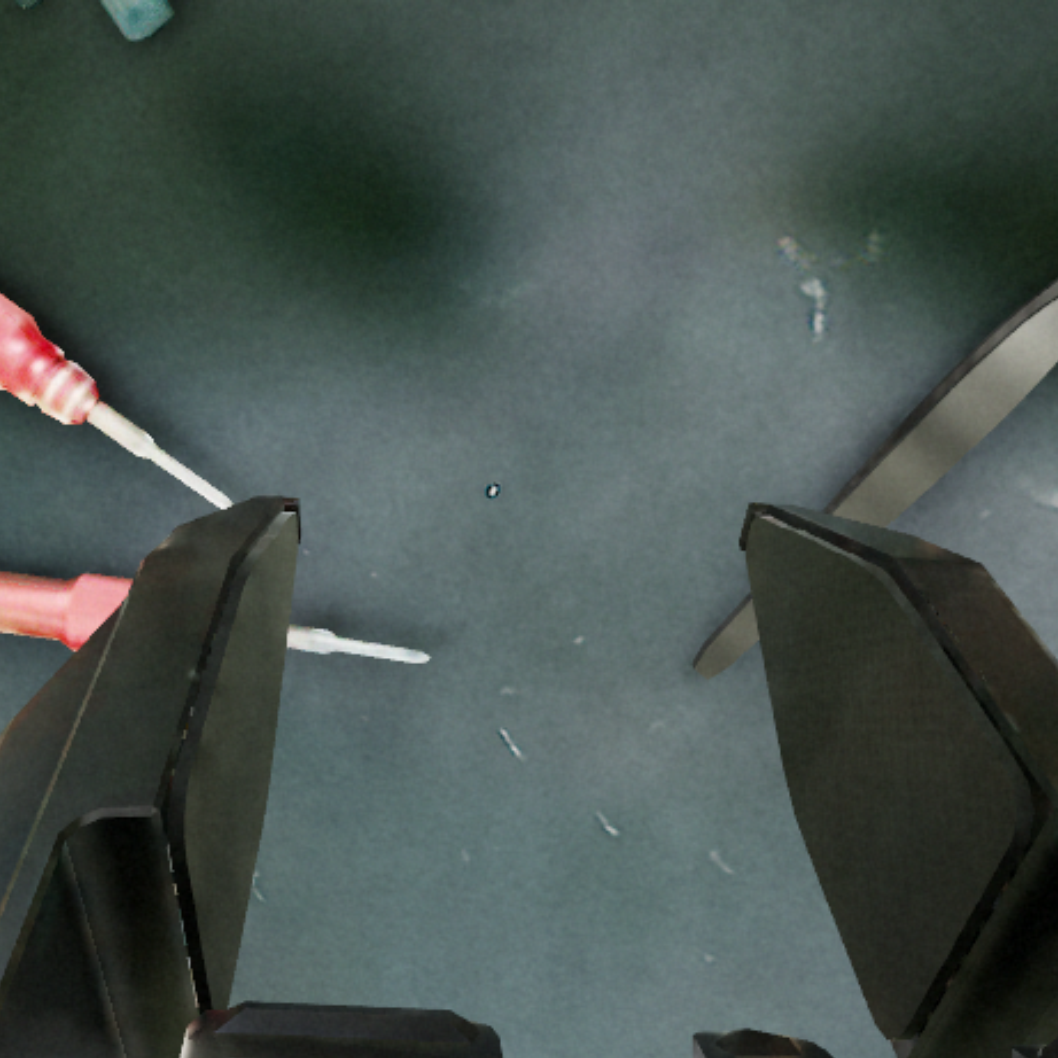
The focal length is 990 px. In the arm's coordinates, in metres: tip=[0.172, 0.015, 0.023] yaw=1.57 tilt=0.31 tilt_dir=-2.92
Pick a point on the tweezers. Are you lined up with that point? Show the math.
Tweezers: pixel (1001, 361)
Where the gripper would land: (527, 444)
Offset right in the picture: about 0.063 m
Offset up in the picture: about 0.015 m
Picture right, in the arm's axes = (cos(yaw), sin(yaw)) = (cos(1.57), sin(1.57)) = (0.001, 1.000)
Picture up, in the arm's axes = (-sin(yaw), cos(yaw)) = (-1.000, 0.001)
Move = offset right * picture right + offset up * picture up = 0.063 * (0.001, 1.000) + 0.015 * (-1.000, 0.001) = (-0.015, 0.063) m
Goal = tip + move = (0.172, 0.015) + (-0.015, 0.063) = (0.157, 0.078) m
Distance to move = sqrt((-0.015)^2 + 0.063^2) = 0.065 m
Lined up (within 0.02 m)? 0.065 >= 0.02, so no
